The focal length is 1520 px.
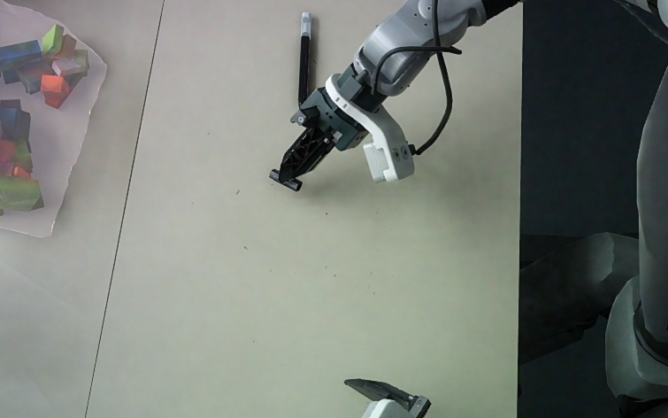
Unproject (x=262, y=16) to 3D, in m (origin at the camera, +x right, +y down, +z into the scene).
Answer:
(-0.079, -0.211, 1.673)

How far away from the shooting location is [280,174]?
1519 mm

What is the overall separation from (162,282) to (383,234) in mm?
227

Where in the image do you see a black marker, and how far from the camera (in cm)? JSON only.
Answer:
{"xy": [304, 42], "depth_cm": 164.4}

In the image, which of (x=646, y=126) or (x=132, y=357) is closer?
(x=646, y=126)

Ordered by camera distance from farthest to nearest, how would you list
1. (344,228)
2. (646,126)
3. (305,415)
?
(344,228), (305,415), (646,126)

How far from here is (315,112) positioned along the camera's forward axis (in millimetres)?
1470

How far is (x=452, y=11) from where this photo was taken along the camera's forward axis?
1435mm

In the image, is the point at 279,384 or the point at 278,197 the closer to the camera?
the point at 279,384

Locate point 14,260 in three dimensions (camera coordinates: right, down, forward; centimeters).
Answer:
(-31.1, 5.0, 148.4)

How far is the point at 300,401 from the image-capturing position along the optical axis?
4.676ft

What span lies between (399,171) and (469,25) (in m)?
0.160

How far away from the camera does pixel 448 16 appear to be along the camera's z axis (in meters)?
1.435

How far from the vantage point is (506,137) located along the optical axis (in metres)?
1.608

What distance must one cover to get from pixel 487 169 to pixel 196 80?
32.2 centimetres

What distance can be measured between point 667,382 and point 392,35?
43.4cm

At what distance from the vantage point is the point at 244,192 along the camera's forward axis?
1547 millimetres

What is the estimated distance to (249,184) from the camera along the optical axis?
155.2 cm
